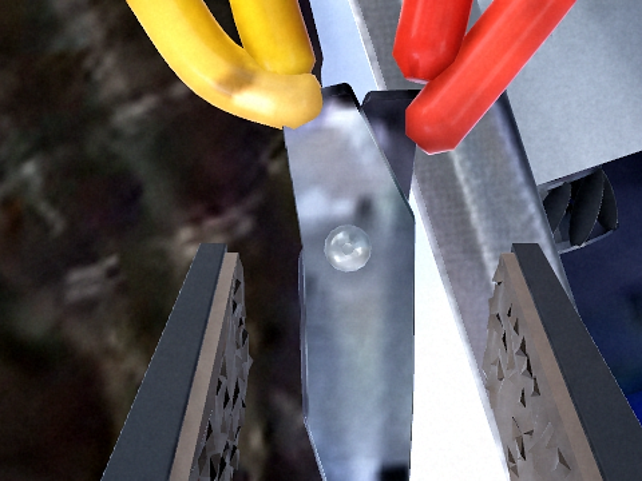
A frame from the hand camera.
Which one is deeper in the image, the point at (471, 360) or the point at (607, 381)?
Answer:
the point at (471, 360)
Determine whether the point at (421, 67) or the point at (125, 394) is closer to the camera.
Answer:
the point at (421, 67)
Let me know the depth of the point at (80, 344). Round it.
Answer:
roughly 21 centimeters
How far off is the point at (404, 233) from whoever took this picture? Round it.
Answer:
roughly 12 centimeters
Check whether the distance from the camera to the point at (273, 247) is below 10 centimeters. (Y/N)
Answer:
N
